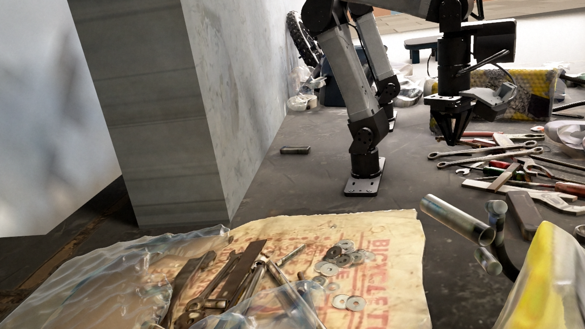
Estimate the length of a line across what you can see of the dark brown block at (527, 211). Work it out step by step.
True size: about 3.9 cm
Edge pixels: (514, 218), (536, 207)
Size in the image = sqrt((536 - 514)^2 + (218 - 207)^2) = 25 px
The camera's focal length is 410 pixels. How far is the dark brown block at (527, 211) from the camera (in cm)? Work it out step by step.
Distance from the camera = focal length * true size / size in the image = 410 * 3.9 / 25 = 64.0 cm
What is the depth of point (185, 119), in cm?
75.8
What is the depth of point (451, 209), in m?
0.502
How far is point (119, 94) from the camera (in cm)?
75.6
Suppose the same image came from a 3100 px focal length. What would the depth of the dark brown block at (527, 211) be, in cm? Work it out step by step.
Distance from the camera = focal length * true size / size in the image = 3100 * 3.9 / 25 = 483.6 cm
